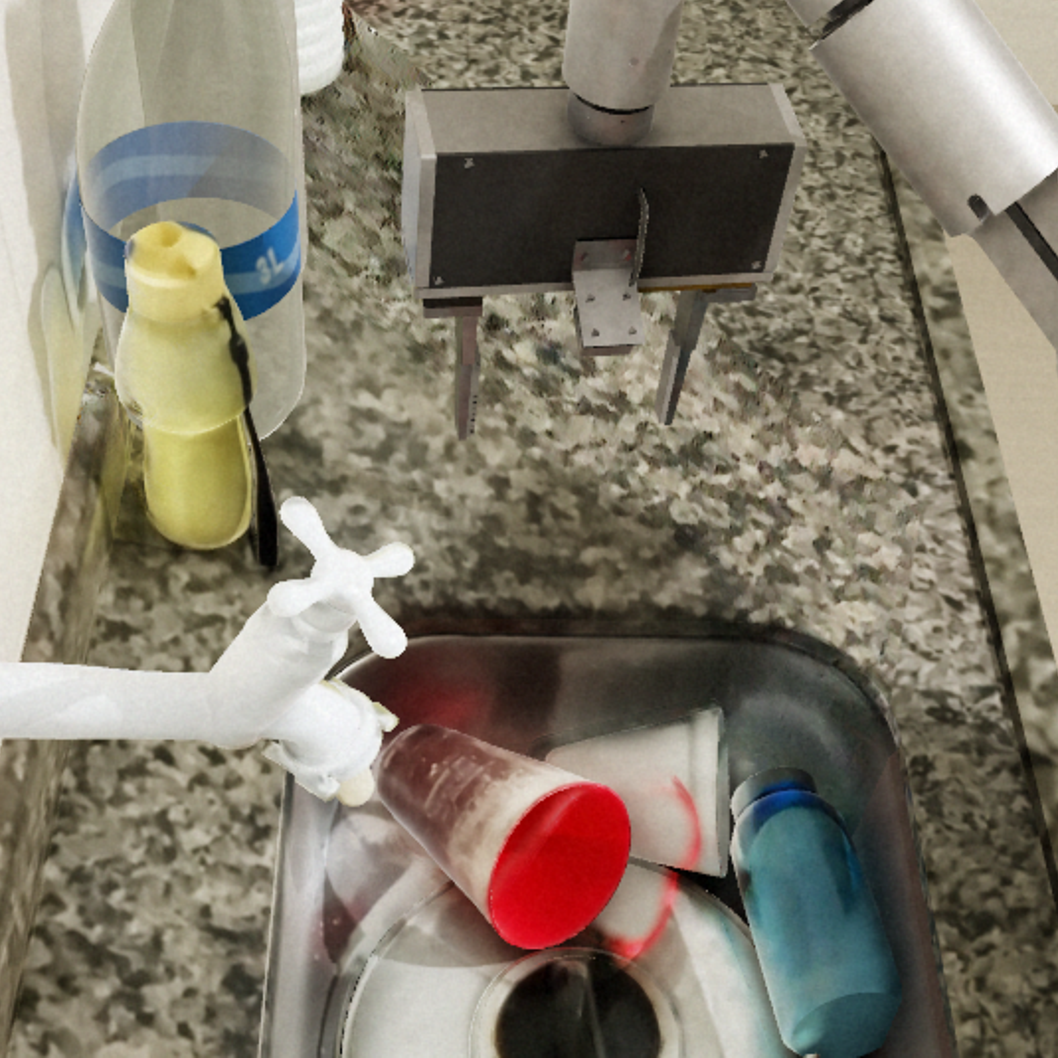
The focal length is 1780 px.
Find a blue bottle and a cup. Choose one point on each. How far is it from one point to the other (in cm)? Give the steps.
Blue bottle: pixel (799, 896), depth: about 89.6 cm
Cup: pixel (542, 873), depth: about 92.9 cm
Gap across the image: about 13.2 cm
Depth gap = 92.9 - 89.6 = 3.3 cm
Total distance = sqrt(gap across the image^2 + depth gap^2) = sqrt(13.2^2 + 3.3^2) = 13.6 cm
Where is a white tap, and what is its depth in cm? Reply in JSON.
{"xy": [277, 681], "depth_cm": 54.8}
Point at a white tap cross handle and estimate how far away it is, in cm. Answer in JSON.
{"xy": [339, 574], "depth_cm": 53.1}
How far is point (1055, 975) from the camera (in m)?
0.826
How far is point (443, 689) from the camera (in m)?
0.958
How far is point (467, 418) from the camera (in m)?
0.840
